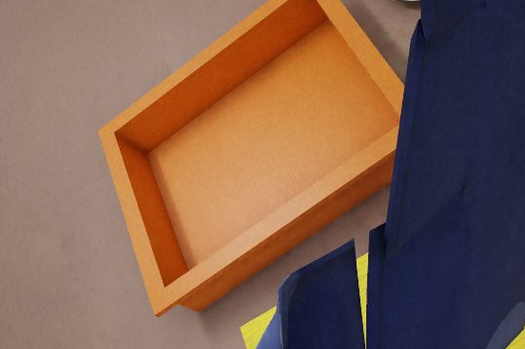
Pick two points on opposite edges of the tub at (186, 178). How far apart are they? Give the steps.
True span ≈ 35.5 cm
Edges: (131, 239), (379, 53)
Span in the image = √((379 - 131)² + (239 - 53)²) = 310 px
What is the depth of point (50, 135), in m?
1.001
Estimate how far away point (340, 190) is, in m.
0.642
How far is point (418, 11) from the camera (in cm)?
77.6
